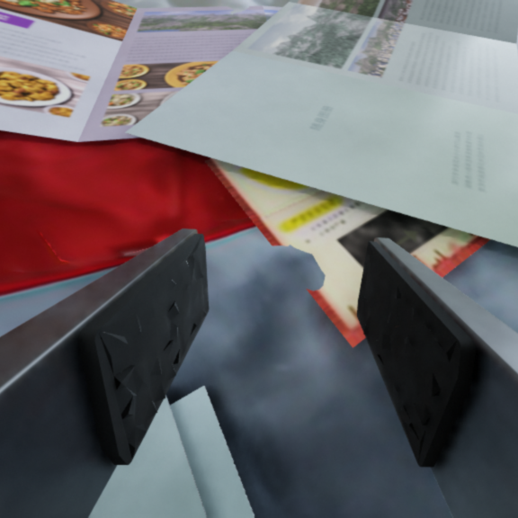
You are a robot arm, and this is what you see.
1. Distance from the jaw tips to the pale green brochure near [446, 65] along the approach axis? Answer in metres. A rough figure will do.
0.19 m ahead.
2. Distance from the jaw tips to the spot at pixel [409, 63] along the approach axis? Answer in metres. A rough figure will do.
0.19 m ahead.
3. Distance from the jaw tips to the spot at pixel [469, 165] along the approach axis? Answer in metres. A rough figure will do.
0.08 m ahead.
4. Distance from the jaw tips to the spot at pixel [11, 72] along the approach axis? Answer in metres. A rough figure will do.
0.13 m ahead.
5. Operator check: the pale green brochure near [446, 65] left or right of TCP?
Should be right.
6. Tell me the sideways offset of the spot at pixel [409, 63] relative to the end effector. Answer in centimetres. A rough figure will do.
From here, 10 cm to the right.
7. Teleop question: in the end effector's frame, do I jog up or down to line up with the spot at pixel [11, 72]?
Move up.
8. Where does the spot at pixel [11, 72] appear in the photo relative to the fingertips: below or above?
In the photo, the spot at pixel [11, 72] is above the fingertips.
